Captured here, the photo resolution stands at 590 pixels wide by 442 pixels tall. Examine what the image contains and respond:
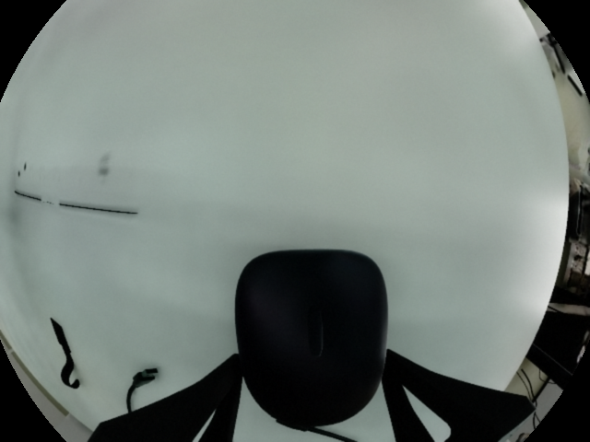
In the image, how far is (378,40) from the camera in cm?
11.1

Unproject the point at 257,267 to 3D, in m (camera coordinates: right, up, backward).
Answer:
(-0.014, -0.017, -0.078)

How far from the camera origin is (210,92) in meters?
0.116

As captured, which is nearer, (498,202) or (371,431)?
(498,202)

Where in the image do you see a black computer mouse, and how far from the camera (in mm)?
(322,357), 68 mm

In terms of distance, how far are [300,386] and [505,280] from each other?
19.7cm

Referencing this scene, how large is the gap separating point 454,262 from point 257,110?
6.53 inches

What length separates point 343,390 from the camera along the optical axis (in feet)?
0.223

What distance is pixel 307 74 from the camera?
11.5 centimetres

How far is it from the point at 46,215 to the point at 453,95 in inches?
15.62

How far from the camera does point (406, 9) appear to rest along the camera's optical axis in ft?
0.348

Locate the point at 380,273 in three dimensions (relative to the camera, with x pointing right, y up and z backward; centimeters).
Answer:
(3.4, -2.1, -8.1)

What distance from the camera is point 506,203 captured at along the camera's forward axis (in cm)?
12.1

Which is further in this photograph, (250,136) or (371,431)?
(371,431)

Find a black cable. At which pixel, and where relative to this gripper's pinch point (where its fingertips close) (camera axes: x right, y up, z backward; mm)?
(139, 378), offset (-143, -65, -28)

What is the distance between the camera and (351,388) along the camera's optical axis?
0.224 ft

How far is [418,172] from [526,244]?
15.4 cm

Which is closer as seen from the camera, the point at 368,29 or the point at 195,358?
the point at 368,29

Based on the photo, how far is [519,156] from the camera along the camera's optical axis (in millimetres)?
116
